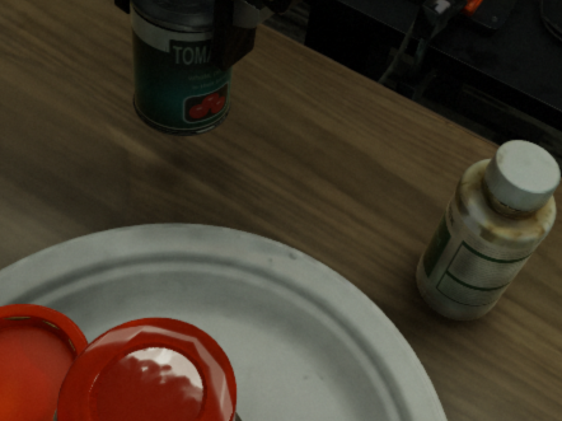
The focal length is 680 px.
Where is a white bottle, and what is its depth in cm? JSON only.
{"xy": [453, 284], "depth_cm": 30.2}
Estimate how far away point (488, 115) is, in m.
1.941
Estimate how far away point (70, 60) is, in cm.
38.2
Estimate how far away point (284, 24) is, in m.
2.087
